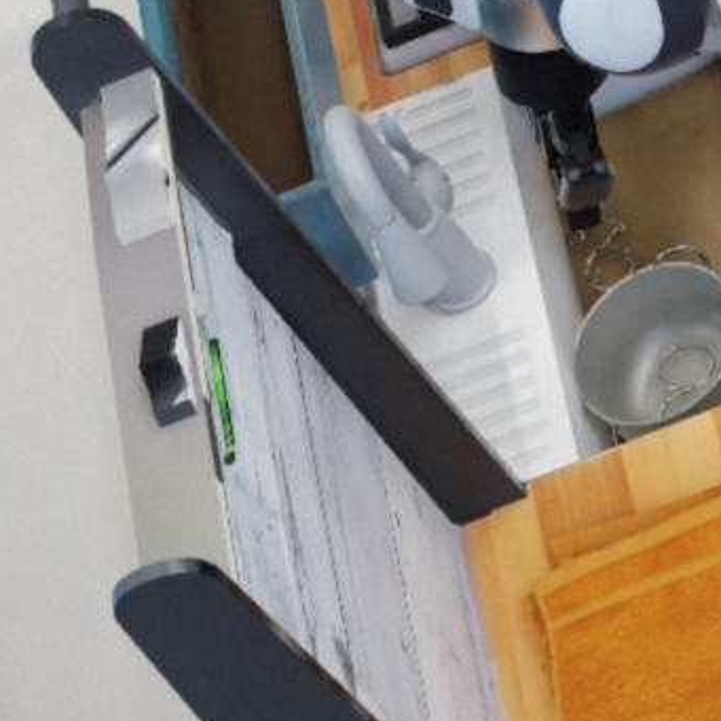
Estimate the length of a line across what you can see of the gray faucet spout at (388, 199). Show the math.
Actual span: about 12.4 cm
Endpoints: (347, 105), (432, 297)
Apparent span = sqrt((432 - 347)^2 + (297 - 105)^2) = 210 px
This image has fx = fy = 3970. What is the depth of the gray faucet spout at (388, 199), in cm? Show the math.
Distance from the camera = focal length * actual span / apparent span = 3970 * 12.4 / 210 = 234.4 cm
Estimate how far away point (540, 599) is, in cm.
235.1
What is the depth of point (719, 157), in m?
2.609
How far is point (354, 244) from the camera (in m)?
2.439
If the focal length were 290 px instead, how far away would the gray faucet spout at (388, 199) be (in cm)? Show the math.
Distance from the camera = focal length * actual span / apparent span = 290 * 12.4 / 210 = 17.1 cm
